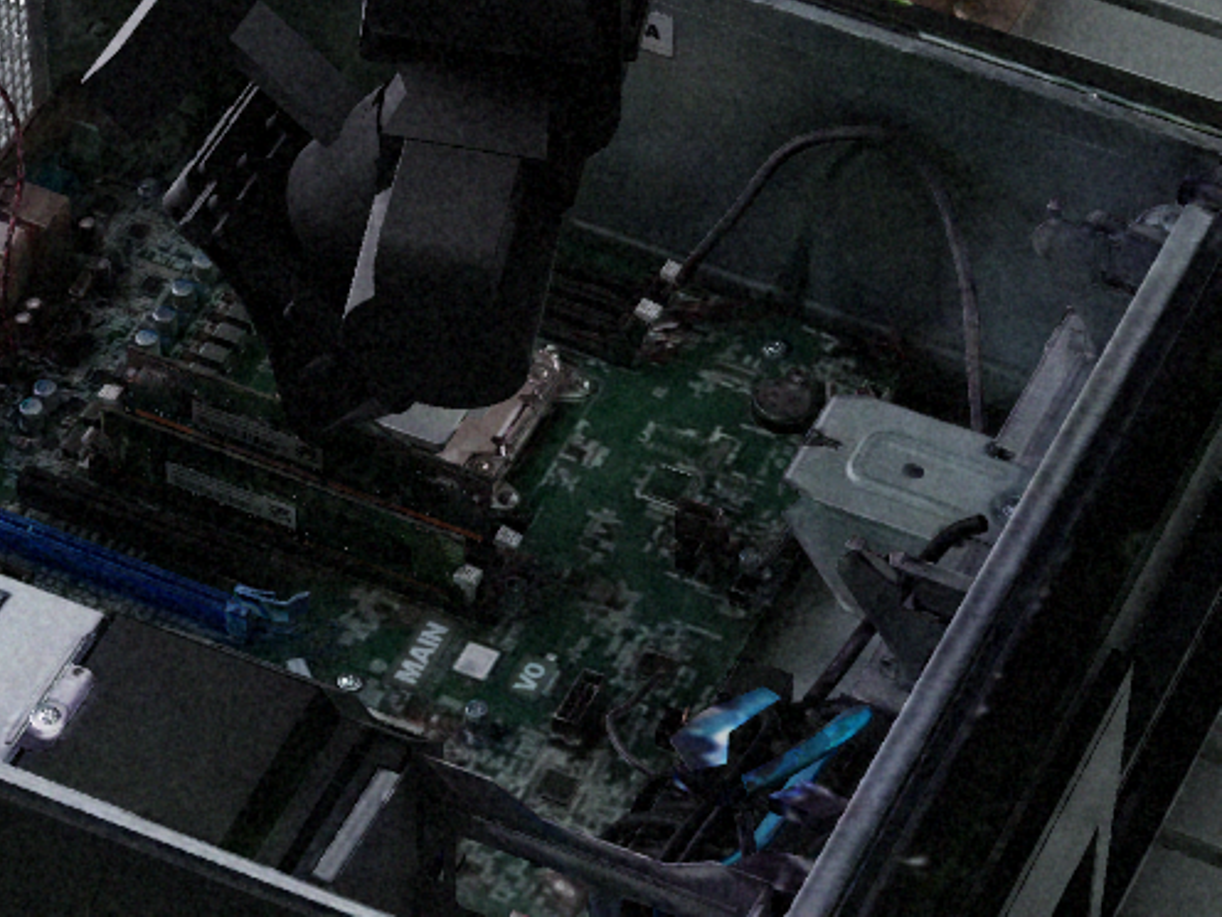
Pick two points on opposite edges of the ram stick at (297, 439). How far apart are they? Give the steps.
Real size ≈ 12.8 cm
Edges: (133, 379), (484, 508)
Size in the image = √((484 - 133)² + (508 - 379)²) = 374 px
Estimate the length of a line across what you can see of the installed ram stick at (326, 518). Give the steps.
Real size ≈ 12.9 cm
Edges: (106, 438), (458, 567)
Size in the image = √((458 - 106)² + (567 - 438)²) = 375 px
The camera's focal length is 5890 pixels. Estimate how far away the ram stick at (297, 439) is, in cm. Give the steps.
Depth = focal length · real size / size in the image = 5890 · 12.8 / 374 = 201.6 cm
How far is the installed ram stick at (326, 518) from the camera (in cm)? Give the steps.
Depth = focal length · real size / size in the image = 5890 · 12.9 / 375 = 202.6 cm
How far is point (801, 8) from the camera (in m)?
1.90
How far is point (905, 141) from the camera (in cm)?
192.0
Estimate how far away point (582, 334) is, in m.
2.00
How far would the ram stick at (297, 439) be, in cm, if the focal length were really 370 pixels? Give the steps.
Depth = focal length · real size / size in the image = 370 · 12.8 / 374 = 12.7 cm
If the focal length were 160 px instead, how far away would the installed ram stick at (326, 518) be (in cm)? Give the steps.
Depth = focal length · real size / size in the image = 160 · 12.9 / 375 = 5.5 cm
